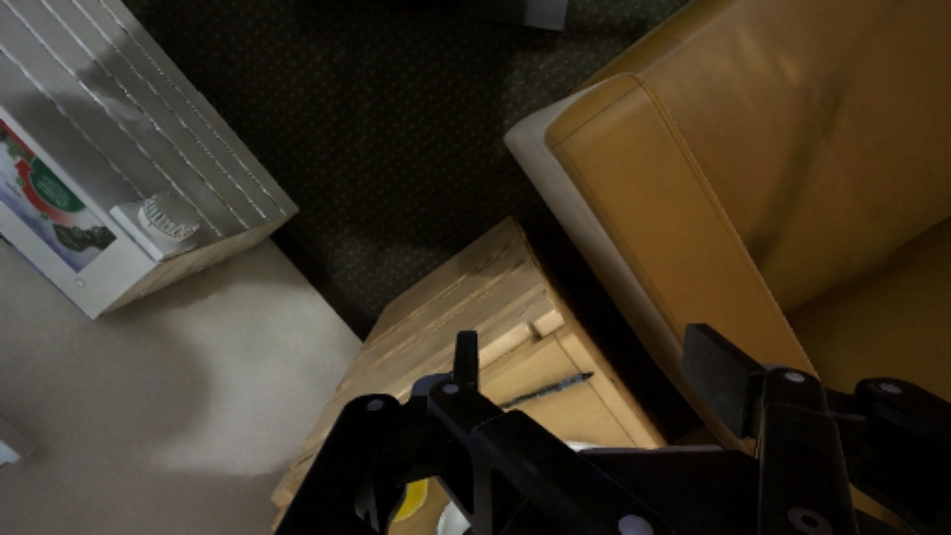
Centering the tool tip on point (613, 391) calls for a sideways translation of 9.4 cm to the right.
Centering the tool tip on point (665, 259) calls for a sideways translation of 14.5 cm to the right.
The straight-line distance between the gripper tips and point (550, 365) is 26.2 cm.
From where the picture was taken, point (665, 259) is about 42.2 cm away.
